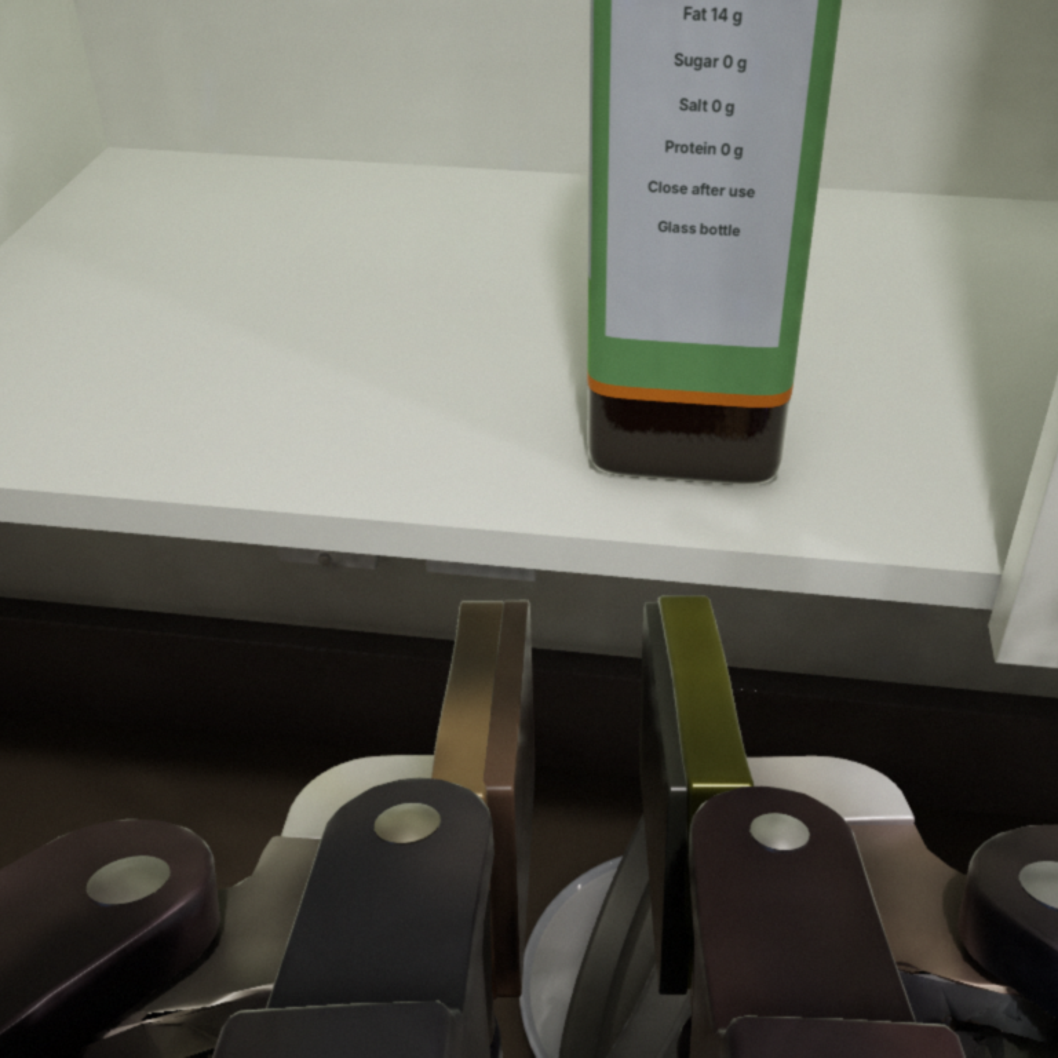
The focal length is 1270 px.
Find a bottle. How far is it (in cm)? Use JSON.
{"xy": [667, 367], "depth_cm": 43.2}
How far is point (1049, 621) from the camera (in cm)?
40.8
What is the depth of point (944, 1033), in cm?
6.6
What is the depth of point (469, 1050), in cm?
7.8
